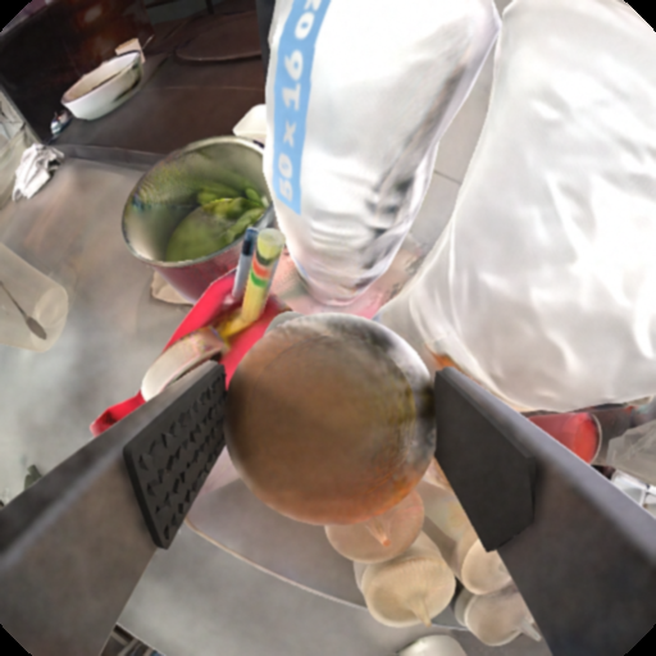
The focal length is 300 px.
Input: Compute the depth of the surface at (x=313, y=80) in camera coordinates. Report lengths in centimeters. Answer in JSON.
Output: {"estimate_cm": 9.6}
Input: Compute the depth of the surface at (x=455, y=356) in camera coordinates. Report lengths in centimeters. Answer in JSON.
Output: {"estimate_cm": 18.3}
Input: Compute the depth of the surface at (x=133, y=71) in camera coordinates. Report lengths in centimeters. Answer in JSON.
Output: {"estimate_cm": 34.8}
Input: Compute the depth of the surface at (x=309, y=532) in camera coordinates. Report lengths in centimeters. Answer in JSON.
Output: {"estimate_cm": 21.7}
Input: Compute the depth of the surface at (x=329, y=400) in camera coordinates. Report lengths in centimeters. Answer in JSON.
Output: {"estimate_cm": 8.3}
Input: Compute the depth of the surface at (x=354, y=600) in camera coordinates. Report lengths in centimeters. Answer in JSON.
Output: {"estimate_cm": 14.2}
